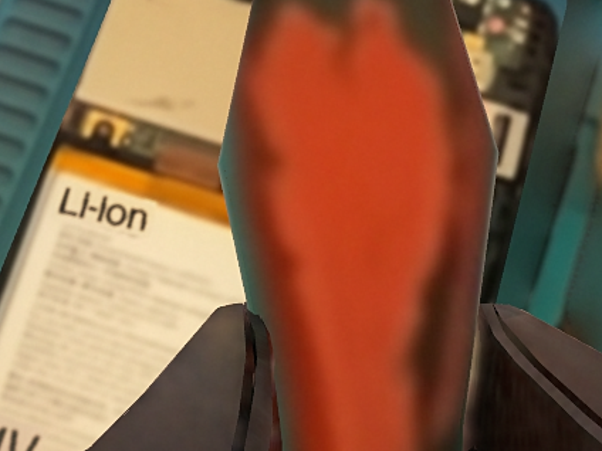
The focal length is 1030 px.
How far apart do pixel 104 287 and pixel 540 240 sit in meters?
0.092

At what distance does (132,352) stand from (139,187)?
34mm

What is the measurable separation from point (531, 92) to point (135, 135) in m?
0.084

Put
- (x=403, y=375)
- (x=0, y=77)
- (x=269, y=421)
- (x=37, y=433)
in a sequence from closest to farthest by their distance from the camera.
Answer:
1. (x=269, y=421)
2. (x=403, y=375)
3. (x=37, y=433)
4. (x=0, y=77)

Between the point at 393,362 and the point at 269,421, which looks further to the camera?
the point at 393,362

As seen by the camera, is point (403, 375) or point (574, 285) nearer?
point (403, 375)

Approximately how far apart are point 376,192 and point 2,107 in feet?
0.541

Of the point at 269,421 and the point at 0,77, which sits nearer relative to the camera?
the point at 269,421

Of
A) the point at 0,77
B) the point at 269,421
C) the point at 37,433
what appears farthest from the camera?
the point at 0,77

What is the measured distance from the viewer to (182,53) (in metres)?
0.221

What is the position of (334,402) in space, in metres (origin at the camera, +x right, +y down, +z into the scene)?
(0.002, 0.013, 0.077)

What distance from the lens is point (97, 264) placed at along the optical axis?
20.8cm

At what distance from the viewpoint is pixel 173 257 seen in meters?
0.209

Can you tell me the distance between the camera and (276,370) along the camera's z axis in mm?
79

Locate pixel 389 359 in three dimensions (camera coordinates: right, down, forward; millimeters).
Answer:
(7, 10, 77)

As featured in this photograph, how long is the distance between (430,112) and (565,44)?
16.2 centimetres

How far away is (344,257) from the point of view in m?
0.079

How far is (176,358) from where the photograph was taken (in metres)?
0.068

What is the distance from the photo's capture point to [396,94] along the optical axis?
82 mm

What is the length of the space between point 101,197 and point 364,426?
0.474ft

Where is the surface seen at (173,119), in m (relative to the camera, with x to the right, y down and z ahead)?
(-0.027, -0.022, 0.217)

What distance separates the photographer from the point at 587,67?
23.2 cm

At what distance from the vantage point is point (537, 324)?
0.265ft
